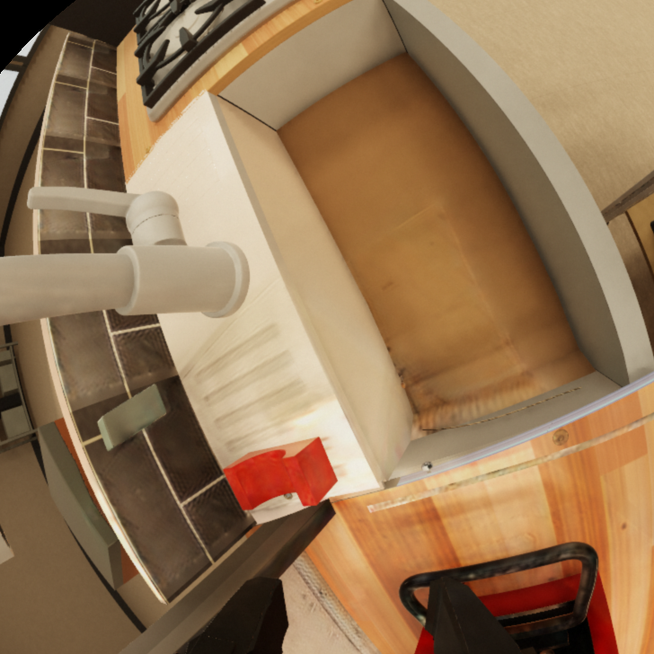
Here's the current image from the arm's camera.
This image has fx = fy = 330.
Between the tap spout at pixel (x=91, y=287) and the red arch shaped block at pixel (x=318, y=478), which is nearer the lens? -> Closer: the tap spout
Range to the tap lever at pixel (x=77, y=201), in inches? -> Approximately 5.3 inches.
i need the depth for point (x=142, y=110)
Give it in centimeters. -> Looks like 25.0 centimeters.
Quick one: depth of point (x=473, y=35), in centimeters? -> Roughly 53.8 centimeters.
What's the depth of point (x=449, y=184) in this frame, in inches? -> Estimated at 9.3 inches.
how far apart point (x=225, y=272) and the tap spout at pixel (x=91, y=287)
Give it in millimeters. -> Roughly 80 millimeters.
